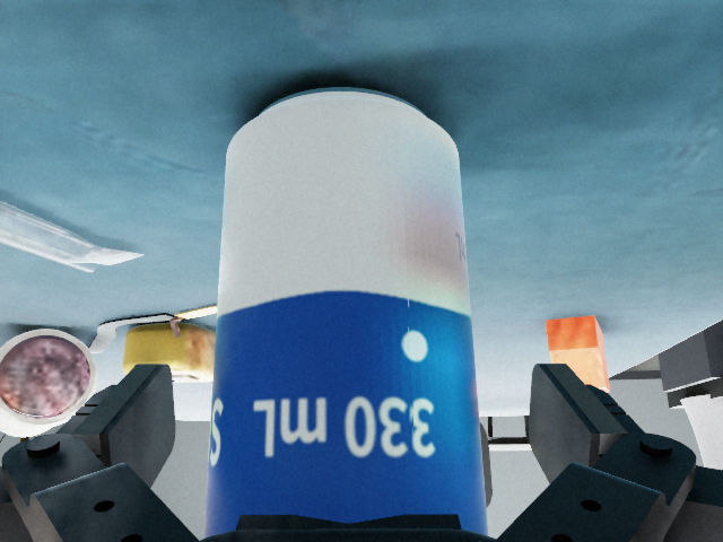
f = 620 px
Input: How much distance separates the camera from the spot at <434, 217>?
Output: 140 mm
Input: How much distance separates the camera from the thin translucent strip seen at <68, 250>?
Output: 233 mm
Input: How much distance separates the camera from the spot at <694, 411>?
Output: 735 mm
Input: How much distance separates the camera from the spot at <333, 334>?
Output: 123 mm
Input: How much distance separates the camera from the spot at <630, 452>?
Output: 101 mm
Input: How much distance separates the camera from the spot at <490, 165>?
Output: 190 mm
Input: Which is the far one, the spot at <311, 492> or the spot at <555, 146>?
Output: the spot at <555, 146>
